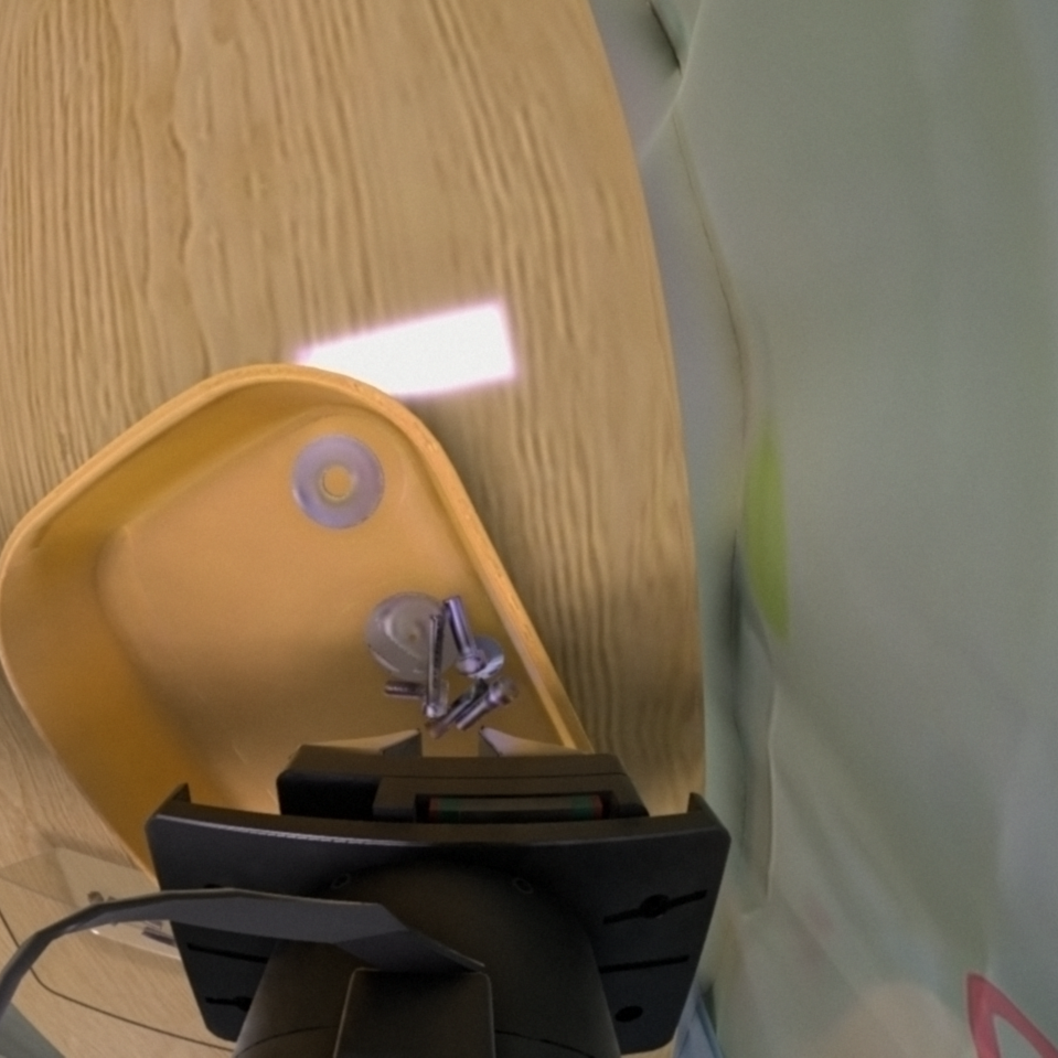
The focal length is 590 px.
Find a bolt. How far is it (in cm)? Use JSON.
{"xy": [434, 709], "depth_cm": 19.7}
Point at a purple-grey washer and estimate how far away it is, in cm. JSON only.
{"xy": [303, 478], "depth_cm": 19.3}
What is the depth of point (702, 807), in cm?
8.9
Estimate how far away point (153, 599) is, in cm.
20.5
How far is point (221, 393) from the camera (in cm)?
13.4
